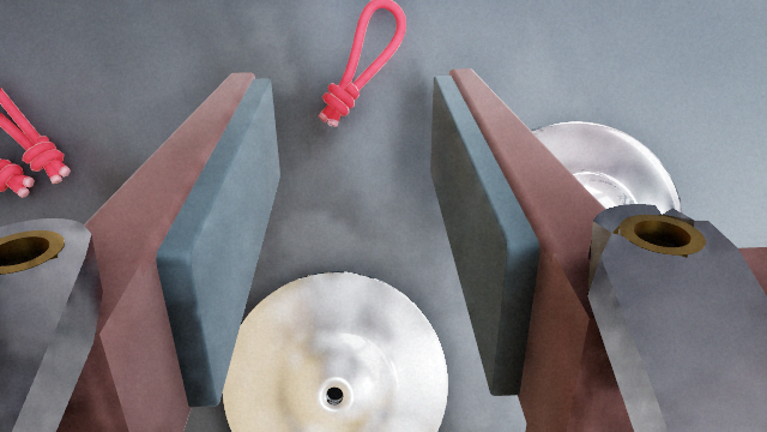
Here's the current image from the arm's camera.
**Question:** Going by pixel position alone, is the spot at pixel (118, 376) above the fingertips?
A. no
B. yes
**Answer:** A

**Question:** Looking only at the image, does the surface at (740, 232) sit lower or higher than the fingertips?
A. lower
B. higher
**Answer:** A

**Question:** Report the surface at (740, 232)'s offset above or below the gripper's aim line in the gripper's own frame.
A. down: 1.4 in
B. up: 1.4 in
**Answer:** A

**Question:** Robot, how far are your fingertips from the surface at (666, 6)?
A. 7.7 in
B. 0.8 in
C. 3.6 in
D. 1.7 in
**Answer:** C

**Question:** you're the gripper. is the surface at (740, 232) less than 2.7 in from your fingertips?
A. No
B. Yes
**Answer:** A

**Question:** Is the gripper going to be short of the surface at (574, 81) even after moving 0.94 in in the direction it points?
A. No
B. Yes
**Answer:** B

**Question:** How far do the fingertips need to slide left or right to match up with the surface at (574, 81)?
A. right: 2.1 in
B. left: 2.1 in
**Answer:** A

